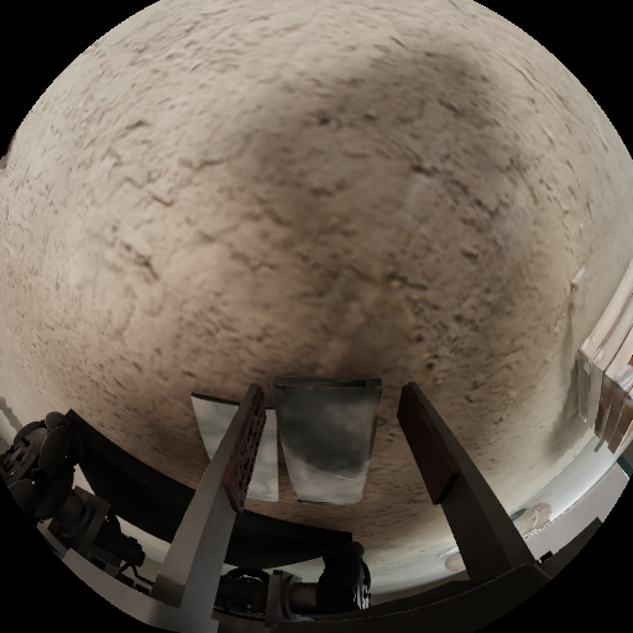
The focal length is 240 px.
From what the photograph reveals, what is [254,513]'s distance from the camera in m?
0.181

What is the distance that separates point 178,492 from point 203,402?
14.0 cm

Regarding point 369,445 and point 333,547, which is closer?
point 369,445

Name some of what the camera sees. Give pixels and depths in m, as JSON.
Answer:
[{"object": "cloudy grey rectangular slab", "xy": [324, 441], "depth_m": 0.118}]

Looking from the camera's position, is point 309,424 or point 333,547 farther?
point 333,547

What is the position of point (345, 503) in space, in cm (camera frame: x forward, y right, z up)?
(14.6, 2.2, -14.2)

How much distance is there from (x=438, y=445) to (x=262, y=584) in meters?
0.272

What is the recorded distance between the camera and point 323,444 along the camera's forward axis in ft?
0.390

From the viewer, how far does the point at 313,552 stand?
0.195m

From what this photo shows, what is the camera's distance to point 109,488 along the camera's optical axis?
0.564 feet

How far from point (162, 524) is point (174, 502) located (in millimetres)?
148

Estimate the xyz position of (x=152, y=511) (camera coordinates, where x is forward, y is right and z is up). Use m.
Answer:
(0.176, -0.196, -0.233)

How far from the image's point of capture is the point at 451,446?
0.063m

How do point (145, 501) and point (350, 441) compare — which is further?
point (145, 501)

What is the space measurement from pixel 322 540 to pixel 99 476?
26.9 cm

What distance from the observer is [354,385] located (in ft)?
0.358

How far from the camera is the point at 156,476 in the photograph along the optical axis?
0.158 metres

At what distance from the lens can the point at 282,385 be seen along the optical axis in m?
0.109
